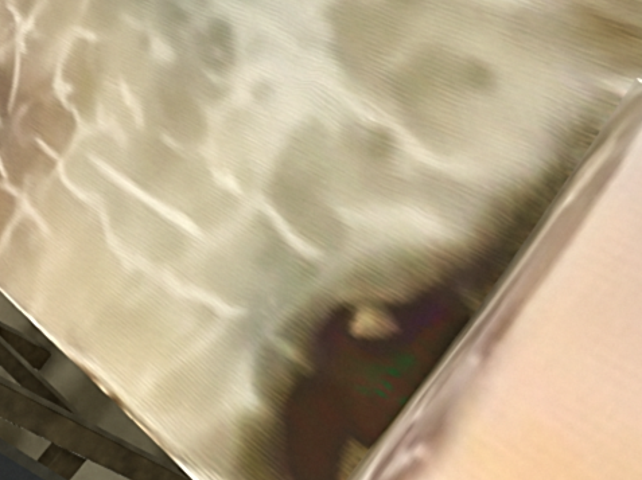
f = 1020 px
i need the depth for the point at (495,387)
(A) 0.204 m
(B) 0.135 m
(A) 0.204 m
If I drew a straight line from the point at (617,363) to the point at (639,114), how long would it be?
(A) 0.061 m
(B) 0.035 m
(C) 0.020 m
(A) 0.061 m
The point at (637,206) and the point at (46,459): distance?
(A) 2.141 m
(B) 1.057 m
(B) 1.057 m
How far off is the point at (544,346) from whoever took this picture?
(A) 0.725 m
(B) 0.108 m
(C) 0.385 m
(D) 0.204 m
(D) 0.204 m
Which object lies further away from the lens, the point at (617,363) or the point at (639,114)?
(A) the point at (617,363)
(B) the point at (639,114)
(B) the point at (639,114)
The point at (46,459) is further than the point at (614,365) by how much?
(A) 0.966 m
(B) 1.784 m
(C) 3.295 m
(A) 0.966 m
